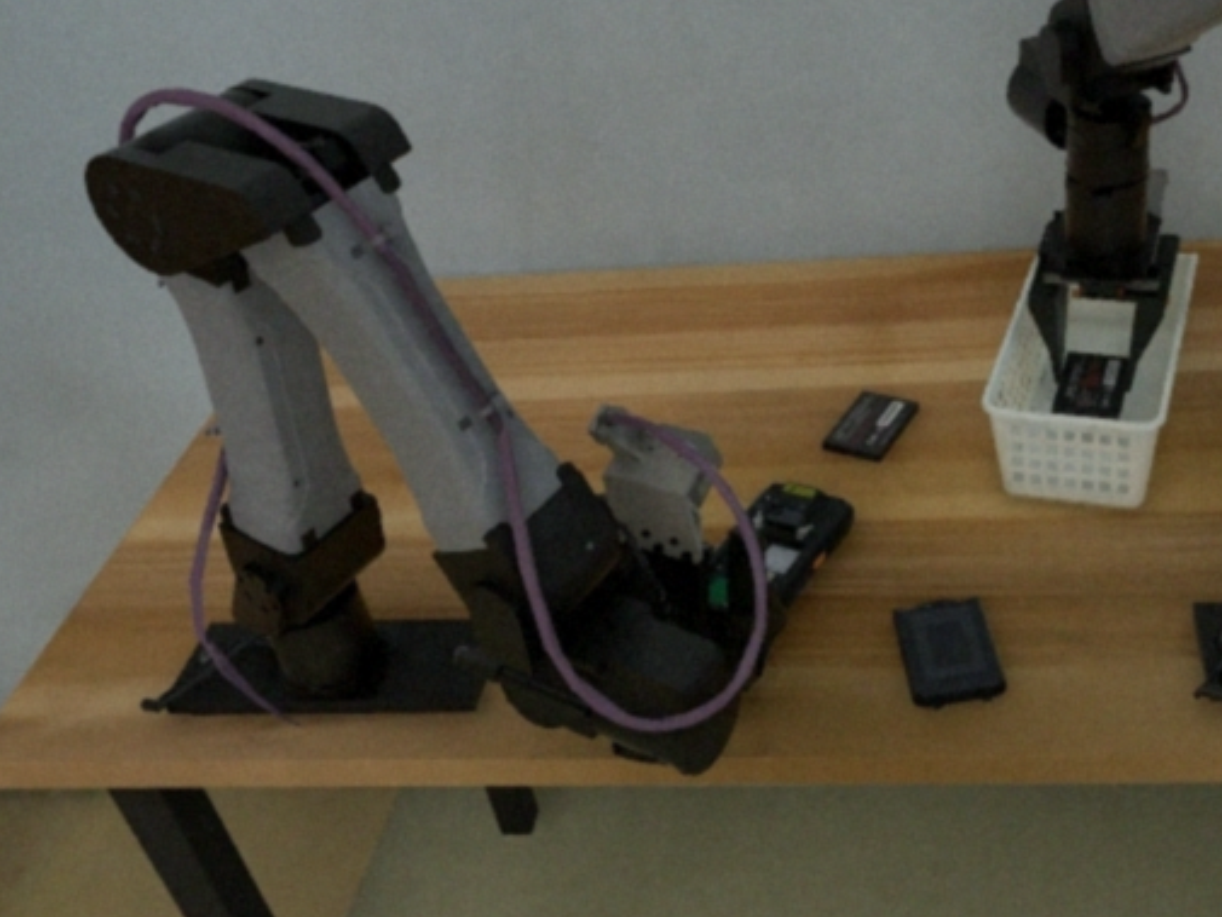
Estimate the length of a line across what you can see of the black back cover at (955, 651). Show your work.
Physical size ≈ 5.9 cm
Edge pixels: (903, 664), (994, 643)
Size in pixels = sqrt((994 - 903)^2 + (664 - 643)^2) = 93 px
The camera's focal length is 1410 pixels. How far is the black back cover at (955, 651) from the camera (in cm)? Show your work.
Depth = focal length * physical size / size in pixels = 1410 * 5.9 / 93 = 89.5 cm
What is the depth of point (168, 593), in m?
1.030
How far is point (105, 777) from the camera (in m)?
0.911
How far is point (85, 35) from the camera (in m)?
1.255
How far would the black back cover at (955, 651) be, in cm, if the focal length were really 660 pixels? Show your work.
Depth = focal length * physical size / size in pixels = 660 * 5.9 / 93 = 41.9 cm
